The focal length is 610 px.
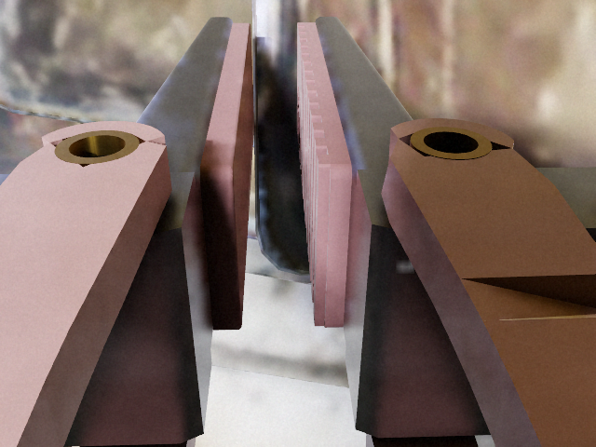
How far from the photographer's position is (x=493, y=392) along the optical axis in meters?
0.03

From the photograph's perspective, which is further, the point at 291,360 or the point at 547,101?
the point at 291,360

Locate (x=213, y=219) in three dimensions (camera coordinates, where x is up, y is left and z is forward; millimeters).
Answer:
(0, 8, 57)

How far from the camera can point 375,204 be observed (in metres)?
0.05

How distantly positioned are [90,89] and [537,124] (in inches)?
4.23

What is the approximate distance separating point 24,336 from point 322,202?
0.114 ft

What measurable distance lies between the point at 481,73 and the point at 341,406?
125mm

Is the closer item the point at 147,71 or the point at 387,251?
the point at 387,251

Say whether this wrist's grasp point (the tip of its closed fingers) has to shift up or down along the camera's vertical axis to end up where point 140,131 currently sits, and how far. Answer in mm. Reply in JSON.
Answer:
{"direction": "down", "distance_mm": 18}

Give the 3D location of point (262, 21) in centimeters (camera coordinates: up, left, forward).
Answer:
(3.7, 0.7, 11.2)

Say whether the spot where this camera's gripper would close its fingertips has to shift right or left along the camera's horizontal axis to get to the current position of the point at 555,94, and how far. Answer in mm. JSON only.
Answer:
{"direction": "right", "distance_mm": 54}

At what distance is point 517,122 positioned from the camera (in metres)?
0.12

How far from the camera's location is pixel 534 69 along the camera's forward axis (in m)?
0.12

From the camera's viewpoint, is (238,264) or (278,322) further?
(278,322)

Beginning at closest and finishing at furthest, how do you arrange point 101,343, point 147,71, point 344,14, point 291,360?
point 101,343 < point 344,14 < point 147,71 < point 291,360

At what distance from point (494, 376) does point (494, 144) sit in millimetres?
24

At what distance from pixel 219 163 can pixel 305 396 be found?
160mm

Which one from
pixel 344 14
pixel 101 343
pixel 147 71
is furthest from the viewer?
pixel 147 71

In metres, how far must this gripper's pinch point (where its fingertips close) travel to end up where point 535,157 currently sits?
0.05

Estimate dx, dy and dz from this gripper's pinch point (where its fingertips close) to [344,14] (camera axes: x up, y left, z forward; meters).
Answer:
(0.016, -0.013, 0.011)

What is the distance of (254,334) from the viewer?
18.3 centimetres

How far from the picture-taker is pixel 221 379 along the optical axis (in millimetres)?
202

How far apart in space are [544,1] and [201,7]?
8.4cm

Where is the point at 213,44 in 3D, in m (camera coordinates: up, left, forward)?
(0.026, 0.012, 0.088)

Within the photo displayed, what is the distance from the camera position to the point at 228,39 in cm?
9.4

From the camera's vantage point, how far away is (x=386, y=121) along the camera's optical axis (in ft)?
0.21

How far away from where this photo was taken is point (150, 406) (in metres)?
0.05
